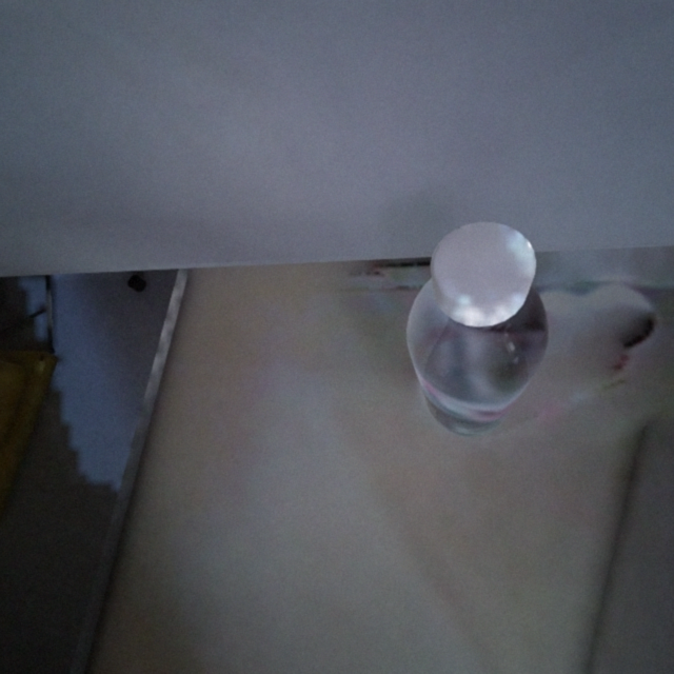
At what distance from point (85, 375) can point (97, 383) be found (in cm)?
2.0

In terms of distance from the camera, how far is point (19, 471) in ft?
1.275

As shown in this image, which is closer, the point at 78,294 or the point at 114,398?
the point at 114,398

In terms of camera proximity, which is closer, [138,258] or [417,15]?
[417,15]

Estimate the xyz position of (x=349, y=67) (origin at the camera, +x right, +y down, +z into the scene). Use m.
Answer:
(0.004, -0.084, 0.124)

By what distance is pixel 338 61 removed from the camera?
12.2cm

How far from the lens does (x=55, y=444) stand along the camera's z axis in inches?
15.27

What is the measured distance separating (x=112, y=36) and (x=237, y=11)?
1.69 inches

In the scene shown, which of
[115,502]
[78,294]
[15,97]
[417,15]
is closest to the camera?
[417,15]

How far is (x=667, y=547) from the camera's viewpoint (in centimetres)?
20.2

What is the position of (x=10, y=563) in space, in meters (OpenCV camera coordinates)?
(-0.293, 0.203, 0.356)

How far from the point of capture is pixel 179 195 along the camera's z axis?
0.194m

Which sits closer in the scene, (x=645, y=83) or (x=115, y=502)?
(x=645, y=83)

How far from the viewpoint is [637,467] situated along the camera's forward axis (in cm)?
26.5

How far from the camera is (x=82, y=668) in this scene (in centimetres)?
31.8

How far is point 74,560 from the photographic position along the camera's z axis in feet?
1.114

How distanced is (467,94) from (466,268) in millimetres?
57

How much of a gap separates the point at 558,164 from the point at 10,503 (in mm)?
508

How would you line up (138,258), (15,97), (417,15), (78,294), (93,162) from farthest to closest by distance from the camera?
(78,294) > (138,258) > (93,162) > (15,97) > (417,15)

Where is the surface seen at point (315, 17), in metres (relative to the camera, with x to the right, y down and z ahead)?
(-0.006, -0.089, 0.111)

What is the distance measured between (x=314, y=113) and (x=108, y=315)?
378 millimetres

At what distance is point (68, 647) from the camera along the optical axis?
0.315 meters

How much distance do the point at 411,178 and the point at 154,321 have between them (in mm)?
330
